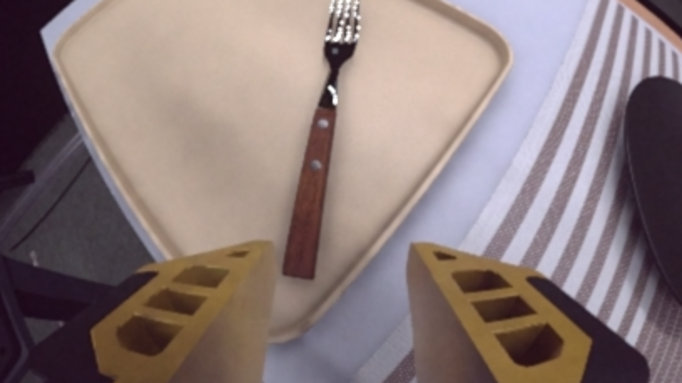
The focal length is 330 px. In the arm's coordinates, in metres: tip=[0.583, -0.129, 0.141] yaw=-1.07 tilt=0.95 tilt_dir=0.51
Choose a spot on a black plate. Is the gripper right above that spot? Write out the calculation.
Black plate: at (661, 121)
Going straight down, the gripper lands at: (344, 276)
Offset right in the picture ~ 0.262 m
Offset up in the picture ~ 0.089 m
Picture right, in the arm's axes = (cos(yaw), sin(yaw)) = (cos(-1.07), sin(-1.07)) = (0.480, -0.877)
Picture up, in the arm's axes = (-sin(yaw), cos(yaw)) = (0.877, 0.480)
Move = offset right * picture right + offset up * picture up = 0.262 * (0.480, -0.877) + 0.089 * (0.877, 0.480) = (0.204, -0.187) m
Goal = tip + move = (0.583, -0.129) + (0.204, -0.187) = (0.787, -0.316) m
Distance to move = sqrt(0.204**2 + (-0.187)**2) = 0.277 m
Lined up (within 0.02 m)? 0.277 >= 0.02, so no
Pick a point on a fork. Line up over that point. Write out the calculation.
Fork: at (320, 136)
Going straight down, the gripper lands at: (344, 276)
Offset right in the picture ~ -0.014 m
Offset up in the picture ~ 0.076 m
Picture right, in the arm's axes = (cos(yaw), sin(yaw)) = (cos(-1.07), sin(-1.07)) = (0.480, -0.877)
Picture up, in the arm's axes = (-sin(yaw), cos(yaw)) = (0.877, 0.480)
Move = offset right * picture right + offset up * picture up = -0.014 * (0.480, -0.877) + 0.076 * (0.877, 0.480) = (0.060, 0.049) m
Goal = tip + move = (0.583, -0.129) + (0.060, 0.049) = (0.643, -0.080) m
Distance to move = sqrt(0.060**2 + 0.049**2) = 0.077 m
Lined up already (within 0.02 m)? 0.077 >= 0.02, so no
